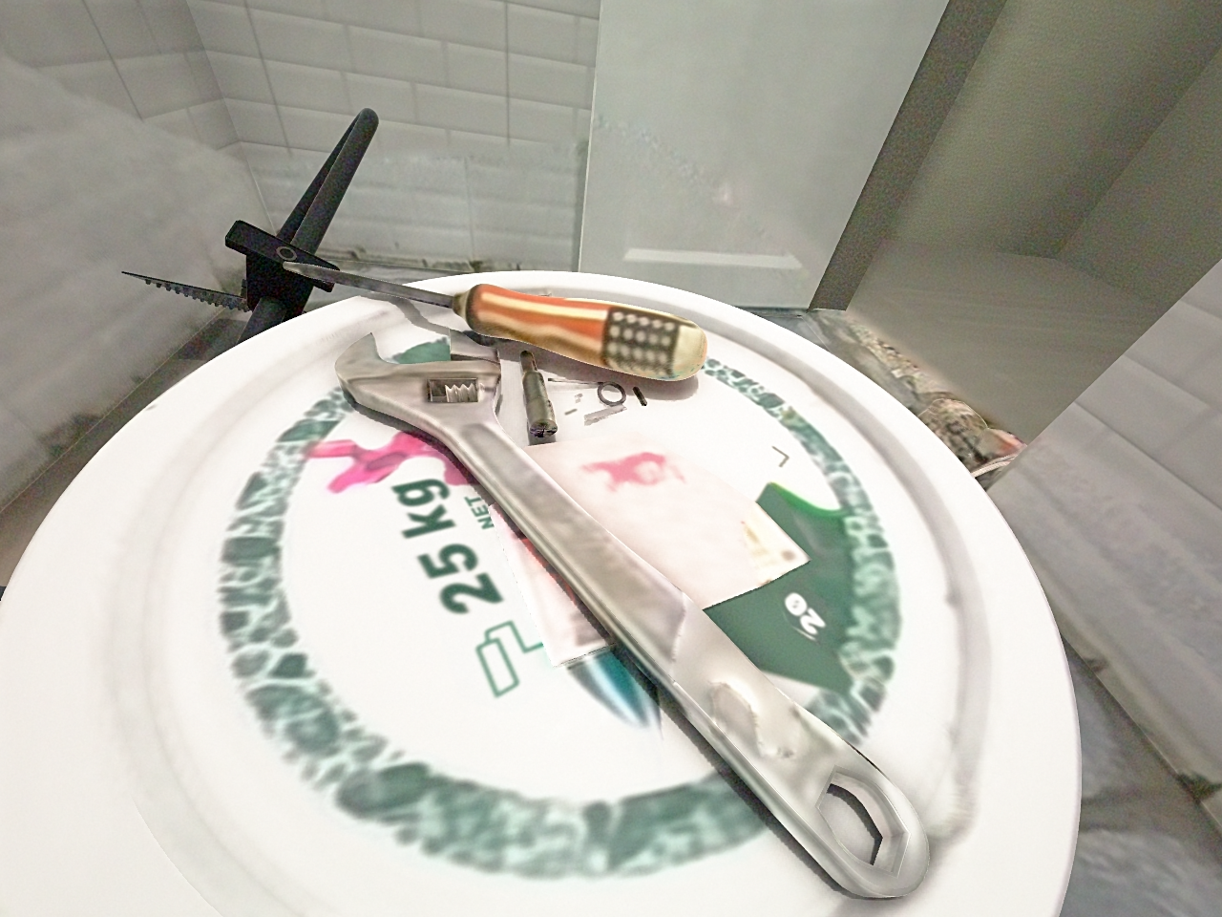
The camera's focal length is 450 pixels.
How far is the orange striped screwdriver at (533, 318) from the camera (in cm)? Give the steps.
Real span ≈ 20.6 cm
Endpoints: (282, 265), (706, 356)
Span in pixels = √((706 − 282)² + (356 − 265)²) = 434 px
Depth = focal length × real span / span in pixels = 450 × 20.6 / 434 = 21.4 cm
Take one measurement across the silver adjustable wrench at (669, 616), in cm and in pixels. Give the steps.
Real span ≈ 21.1 cm
Endpoints: (414, 363), (926, 872)
Span in pixels = √((926 − 414)² + (872 − 363)²) = 722 px
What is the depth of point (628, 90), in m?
0.748
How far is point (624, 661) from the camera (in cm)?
12.9
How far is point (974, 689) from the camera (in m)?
0.124
